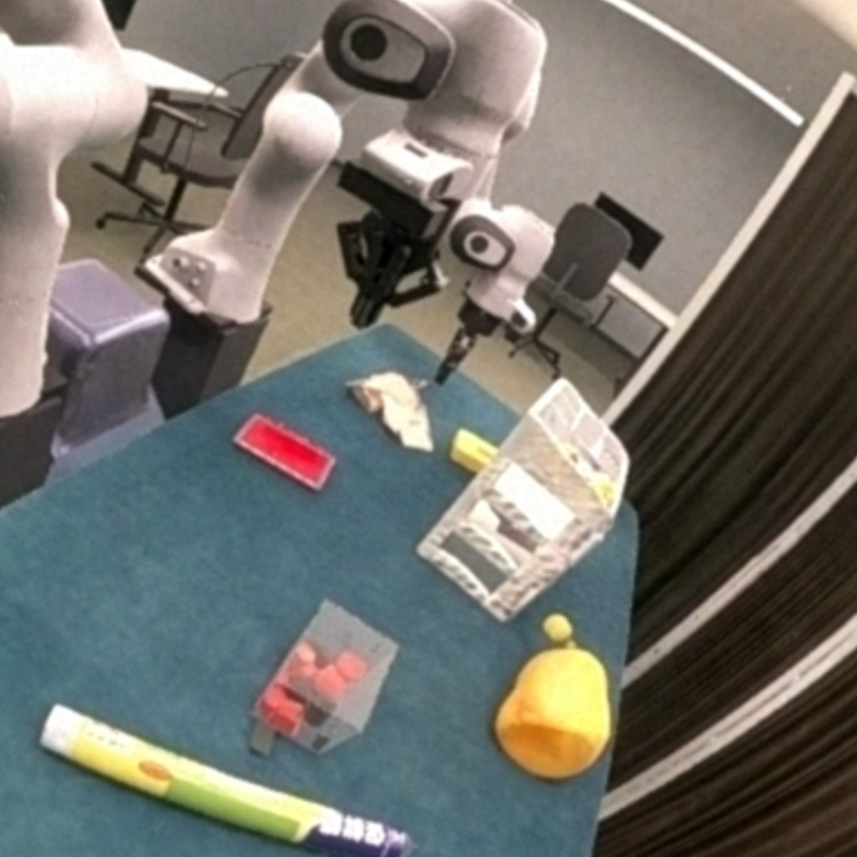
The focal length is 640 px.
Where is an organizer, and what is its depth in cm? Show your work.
Position in the image: (509, 550)
Endpoints: (486, 463), (593, 548)
Size in the image = sqrt((593 - 486)**2 + (548 - 463)**2) = 137 px
Real size ~ 16.5 cm
Distance from the camera = focal length * real size / size in the image = 640 * 16.5 / 137 = 77.1 cm
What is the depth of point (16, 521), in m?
0.56
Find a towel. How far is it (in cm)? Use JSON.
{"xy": [387, 393], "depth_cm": 105.7}
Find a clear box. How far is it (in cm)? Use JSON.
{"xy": [311, 679], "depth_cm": 50.8}
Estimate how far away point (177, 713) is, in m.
0.51
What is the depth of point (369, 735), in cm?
58.0
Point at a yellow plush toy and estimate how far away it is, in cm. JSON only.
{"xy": [574, 701], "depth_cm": 61.4}
